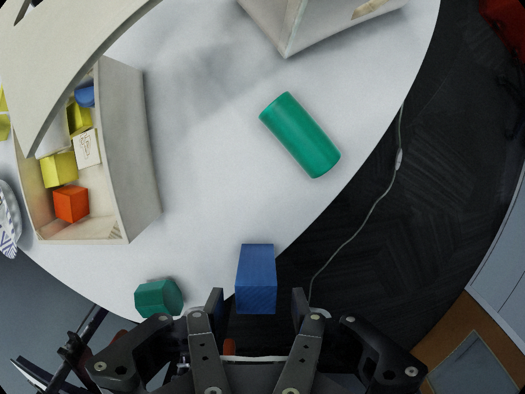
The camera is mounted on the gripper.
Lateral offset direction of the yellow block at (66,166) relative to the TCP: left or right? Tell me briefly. Left, as far as I can tell.
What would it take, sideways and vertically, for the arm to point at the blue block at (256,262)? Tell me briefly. You'd go 0.0 inches to the left and 0.9 inches up.
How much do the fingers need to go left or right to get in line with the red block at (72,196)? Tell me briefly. Close to 7.0 inches to the left.
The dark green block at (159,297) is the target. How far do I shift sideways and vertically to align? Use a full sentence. Move 3.7 inches to the left and 0.9 inches down to align with the dark green block at (159,297).
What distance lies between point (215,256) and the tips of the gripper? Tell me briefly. Around 2.7 inches, I'd say.
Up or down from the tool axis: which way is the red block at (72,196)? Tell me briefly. You'd move up.
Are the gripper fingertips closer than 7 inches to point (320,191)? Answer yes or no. Yes.
